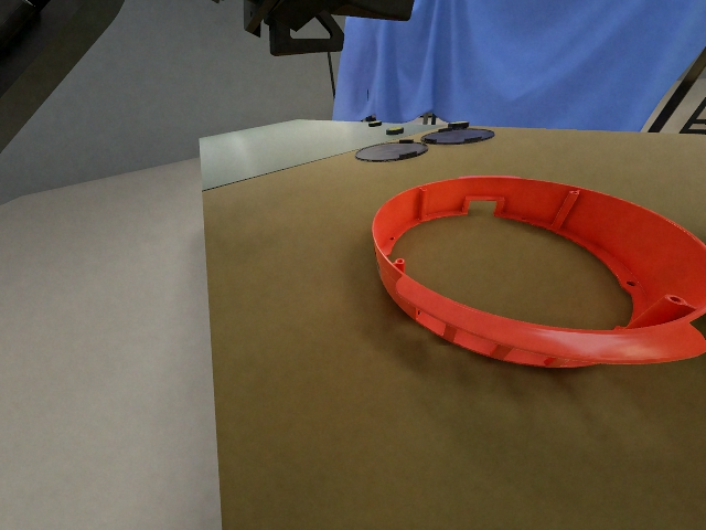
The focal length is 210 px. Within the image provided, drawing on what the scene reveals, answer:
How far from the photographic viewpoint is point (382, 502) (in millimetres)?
96

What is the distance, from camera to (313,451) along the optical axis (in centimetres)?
11.3

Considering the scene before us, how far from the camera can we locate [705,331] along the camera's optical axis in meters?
0.135

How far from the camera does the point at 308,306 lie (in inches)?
7.56

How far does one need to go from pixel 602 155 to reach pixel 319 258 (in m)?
0.555

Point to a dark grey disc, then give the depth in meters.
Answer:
[481, 134], 0.620 meters

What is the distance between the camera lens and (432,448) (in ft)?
0.354

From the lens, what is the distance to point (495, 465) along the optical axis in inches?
3.97

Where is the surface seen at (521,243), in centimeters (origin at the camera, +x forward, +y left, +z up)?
(22.4, -18.0, 2.3)

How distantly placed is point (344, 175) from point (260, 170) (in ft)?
0.985

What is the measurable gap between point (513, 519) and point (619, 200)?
25.2 cm

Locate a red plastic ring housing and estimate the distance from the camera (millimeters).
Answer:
[661, 278], 149 millimeters

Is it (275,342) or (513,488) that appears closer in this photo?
(513,488)

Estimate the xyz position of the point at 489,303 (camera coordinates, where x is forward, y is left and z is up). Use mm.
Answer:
(171, -111, -31)

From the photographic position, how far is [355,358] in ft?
0.490

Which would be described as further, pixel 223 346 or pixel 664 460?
pixel 223 346

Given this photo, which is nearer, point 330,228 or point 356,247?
point 356,247

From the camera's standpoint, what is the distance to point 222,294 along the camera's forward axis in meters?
0.219

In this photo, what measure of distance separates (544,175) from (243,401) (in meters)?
0.506
